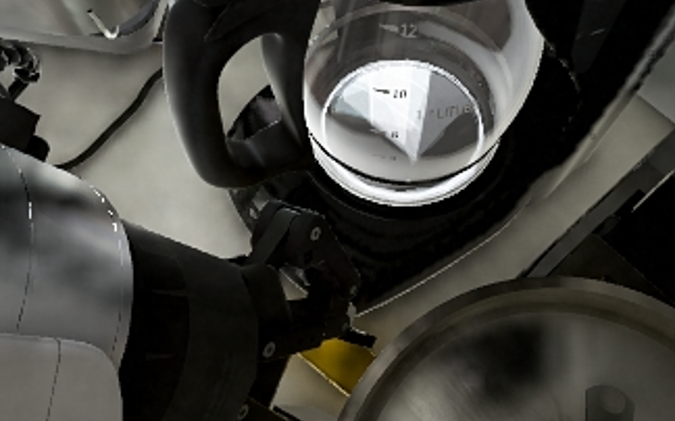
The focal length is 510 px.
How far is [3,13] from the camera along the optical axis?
356 millimetres

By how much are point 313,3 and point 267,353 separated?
5.24 inches

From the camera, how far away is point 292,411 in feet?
0.84

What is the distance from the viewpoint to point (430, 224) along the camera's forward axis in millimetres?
302

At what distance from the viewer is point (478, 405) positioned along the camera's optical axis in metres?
0.18

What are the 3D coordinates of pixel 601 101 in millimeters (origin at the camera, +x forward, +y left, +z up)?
(250, -136, 54)

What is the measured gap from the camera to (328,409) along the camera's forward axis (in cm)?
30.2

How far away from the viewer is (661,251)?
0.31m

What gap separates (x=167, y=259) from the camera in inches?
5.75

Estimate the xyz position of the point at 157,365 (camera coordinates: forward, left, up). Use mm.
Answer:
(128, 43, -39)

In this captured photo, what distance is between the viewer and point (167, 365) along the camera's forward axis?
0.13m

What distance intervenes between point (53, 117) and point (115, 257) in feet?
1.12

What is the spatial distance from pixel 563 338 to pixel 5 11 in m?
0.38

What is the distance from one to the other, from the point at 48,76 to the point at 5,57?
0.683ft

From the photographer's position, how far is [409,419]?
19.1cm

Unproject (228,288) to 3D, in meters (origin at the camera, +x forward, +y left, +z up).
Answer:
(0.164, 0.033, -0.026)

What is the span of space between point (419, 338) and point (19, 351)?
5.66 inches
